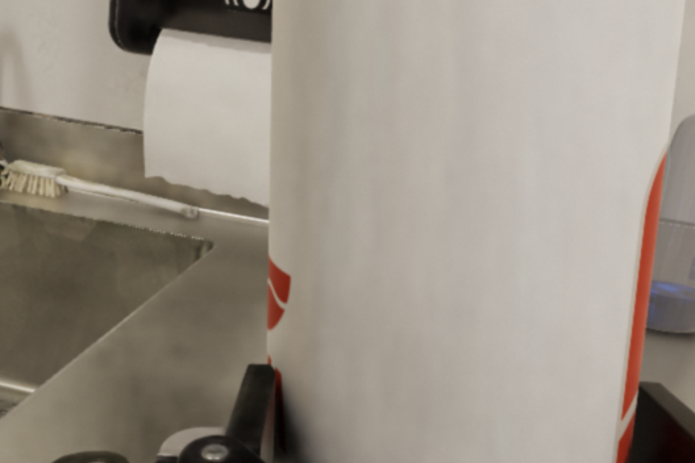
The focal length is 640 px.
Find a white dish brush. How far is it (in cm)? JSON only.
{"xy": [57, 179], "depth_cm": 85.4}
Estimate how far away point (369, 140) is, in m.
0.12
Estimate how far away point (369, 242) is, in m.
0.12
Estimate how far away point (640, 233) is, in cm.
12.5
